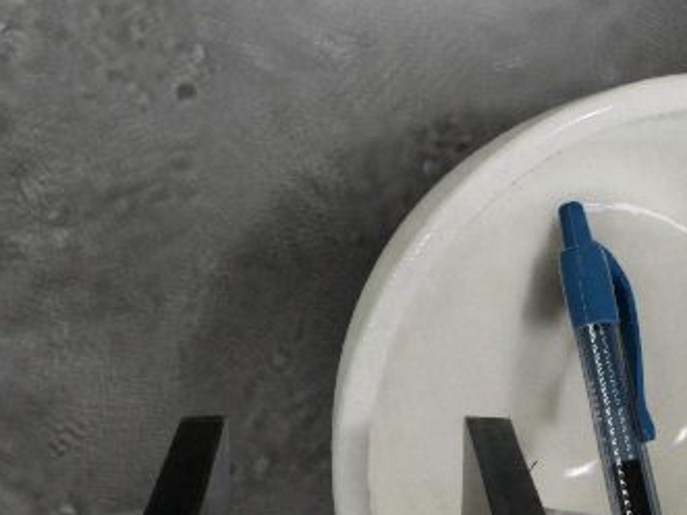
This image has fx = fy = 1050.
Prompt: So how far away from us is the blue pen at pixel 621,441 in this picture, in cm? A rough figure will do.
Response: 21 cm.

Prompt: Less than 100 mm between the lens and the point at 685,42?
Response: No.

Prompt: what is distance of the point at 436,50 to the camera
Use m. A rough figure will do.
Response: 0.23 m.

